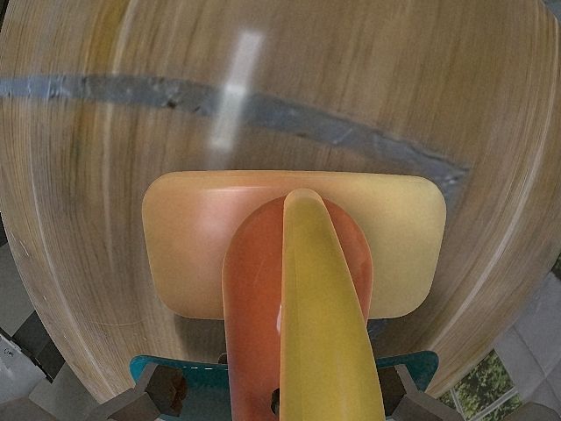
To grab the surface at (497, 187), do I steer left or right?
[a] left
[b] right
b
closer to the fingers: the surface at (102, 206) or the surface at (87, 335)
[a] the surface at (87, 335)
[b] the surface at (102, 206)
b
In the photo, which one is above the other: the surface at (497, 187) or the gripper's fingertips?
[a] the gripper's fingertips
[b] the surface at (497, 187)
b
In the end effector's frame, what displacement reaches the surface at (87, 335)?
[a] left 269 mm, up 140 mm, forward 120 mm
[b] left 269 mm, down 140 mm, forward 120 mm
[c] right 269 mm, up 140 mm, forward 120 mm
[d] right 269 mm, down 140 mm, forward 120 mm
b
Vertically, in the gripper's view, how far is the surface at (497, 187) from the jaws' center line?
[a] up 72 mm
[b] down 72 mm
a
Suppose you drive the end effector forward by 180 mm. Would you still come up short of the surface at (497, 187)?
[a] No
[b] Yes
a
